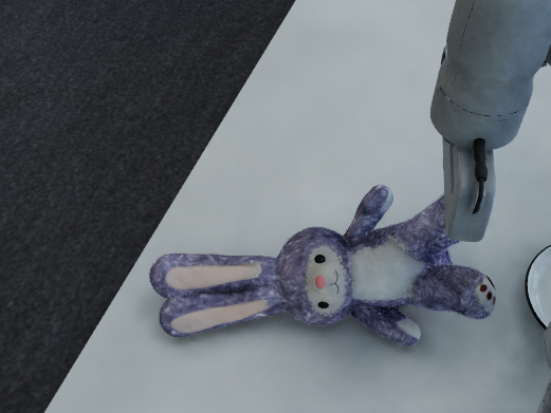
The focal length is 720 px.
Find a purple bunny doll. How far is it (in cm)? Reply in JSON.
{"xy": [302, 286], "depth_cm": 85.9}
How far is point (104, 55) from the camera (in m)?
2.44
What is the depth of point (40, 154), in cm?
213.9
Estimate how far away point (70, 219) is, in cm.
198.2
